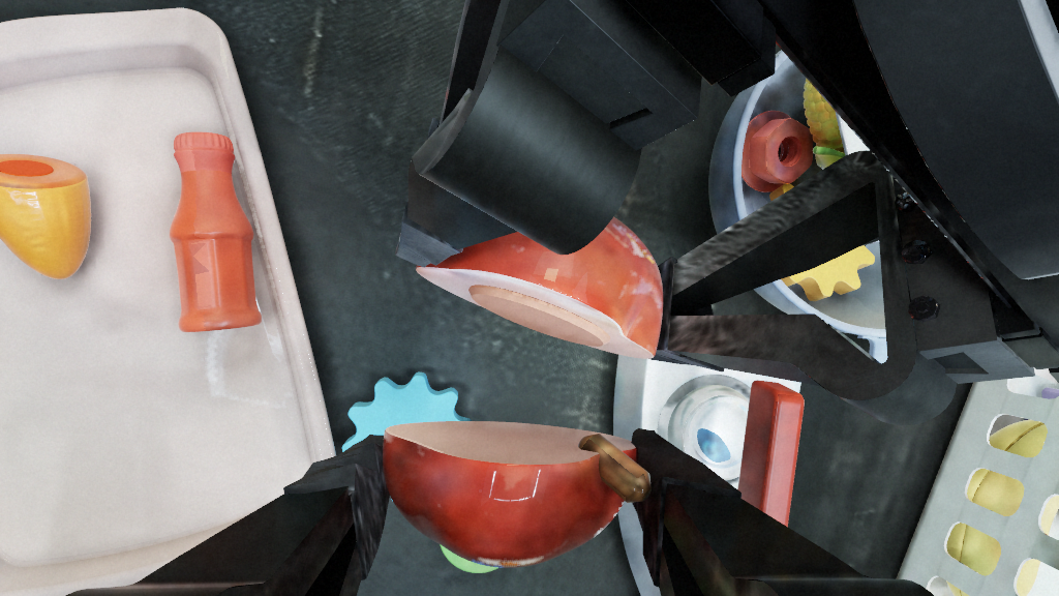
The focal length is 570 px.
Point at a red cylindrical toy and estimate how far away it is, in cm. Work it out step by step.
Pixel: (205, 212)
Opposite edges: (201, 132), (221, 329)
Size in pixels = √((221 − 201)² + (329 − 132)²) = 198 px
Actual size ≈ 7.3 cm
Distance = focal length × actual size ÷ size in pixels = 570 × 7.3 ÷ 198 = 21.0 cm
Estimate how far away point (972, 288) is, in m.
0.095
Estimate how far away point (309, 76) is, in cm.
23.6
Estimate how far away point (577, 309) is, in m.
0.109
